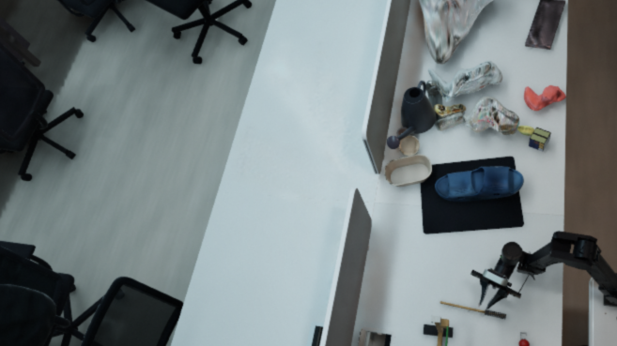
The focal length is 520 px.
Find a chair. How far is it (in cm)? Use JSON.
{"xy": [6, 286], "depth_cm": 212.8}
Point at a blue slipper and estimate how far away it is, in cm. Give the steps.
Pixel: (478, 188)
Edges: (434, 188), (523, 179)
Size in the image = √((523 - 434)² + (188 - 179)²) = 89 px
Real size ≈ 32.8 cm
Depth = focal length · real size / size in the image = 520 · 32.8 / 89 = 191.6 cm
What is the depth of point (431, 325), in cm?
183.5
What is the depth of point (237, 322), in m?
2.042
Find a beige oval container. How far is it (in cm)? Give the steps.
Pixel: (421, 170)
Edges: (385, 175), (431, 166)
Size in the image = √((431 - 385)² + (175 - 166)²) = 47 px
Real size ≈ 18.9 cm
Depth = focal length · real size / size in the image = 520 · 18.9 / 47 = 209.1 cm
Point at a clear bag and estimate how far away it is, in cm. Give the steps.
Pixel: (473, 76)
Edges: (426, 90), (494, 64)
Size in the image = √((494 - 426)² + (90 - 64)²) = 73 px
Real size ≈ 29.1 cm
Depth = focal length · real size / size in the image = 520 · 29.1 / 73 = 207.3 cm
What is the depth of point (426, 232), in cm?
199.8
